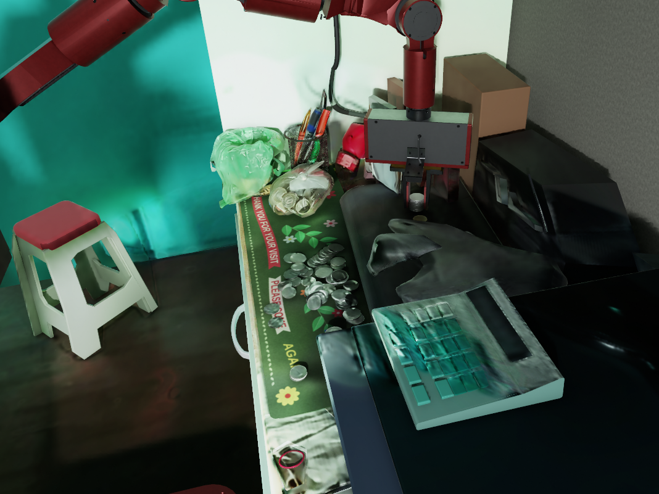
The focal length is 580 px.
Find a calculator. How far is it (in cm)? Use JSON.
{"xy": [492, 373], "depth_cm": 47.3}
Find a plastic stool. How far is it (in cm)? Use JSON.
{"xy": [76, 230], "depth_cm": 189.3}
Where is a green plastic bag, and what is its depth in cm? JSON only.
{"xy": [245, 164], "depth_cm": 102.5}
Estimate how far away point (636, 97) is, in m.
0.790
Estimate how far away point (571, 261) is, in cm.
76.8
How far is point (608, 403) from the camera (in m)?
0.462
